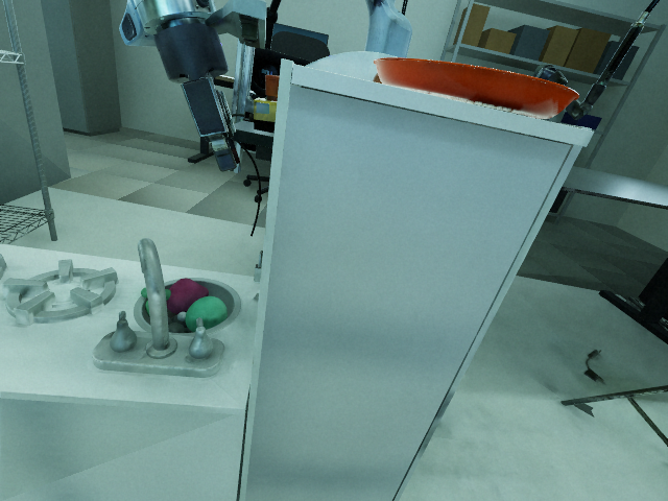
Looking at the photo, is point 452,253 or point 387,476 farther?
point 387,476

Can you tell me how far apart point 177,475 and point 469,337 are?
1.470 feet

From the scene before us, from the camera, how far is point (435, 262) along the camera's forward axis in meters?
0.32

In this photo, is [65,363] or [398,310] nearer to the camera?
[398,310]

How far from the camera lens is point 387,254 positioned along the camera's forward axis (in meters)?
0.31

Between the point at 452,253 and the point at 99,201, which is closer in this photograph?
the point at 452,253

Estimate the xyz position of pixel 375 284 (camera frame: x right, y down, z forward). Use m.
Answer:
(0.042, 0.034, 0.323)

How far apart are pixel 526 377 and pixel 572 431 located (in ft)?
0.70

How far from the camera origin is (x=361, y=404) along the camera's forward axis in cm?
40.5

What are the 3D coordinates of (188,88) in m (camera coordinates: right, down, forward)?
(-0.160, -0.178, 0.351)

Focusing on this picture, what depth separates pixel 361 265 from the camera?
0.31 m

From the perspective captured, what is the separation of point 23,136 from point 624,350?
3.15 m

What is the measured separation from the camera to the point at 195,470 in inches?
17.92

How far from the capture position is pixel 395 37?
0.76m

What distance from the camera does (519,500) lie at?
0.80 metres

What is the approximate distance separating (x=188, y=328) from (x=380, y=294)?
1.248 ft

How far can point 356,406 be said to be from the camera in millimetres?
407
